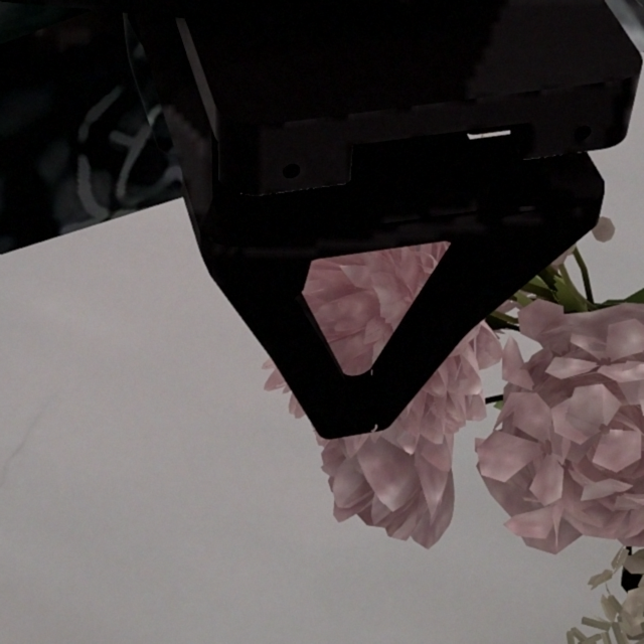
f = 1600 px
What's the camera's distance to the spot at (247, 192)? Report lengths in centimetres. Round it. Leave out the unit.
23

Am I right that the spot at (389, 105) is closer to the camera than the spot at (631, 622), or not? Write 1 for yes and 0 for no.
1

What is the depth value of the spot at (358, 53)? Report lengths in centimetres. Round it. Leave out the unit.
24

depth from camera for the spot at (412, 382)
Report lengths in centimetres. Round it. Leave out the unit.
31

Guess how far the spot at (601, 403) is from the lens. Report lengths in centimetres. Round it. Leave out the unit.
31

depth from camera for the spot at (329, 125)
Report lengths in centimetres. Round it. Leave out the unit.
23

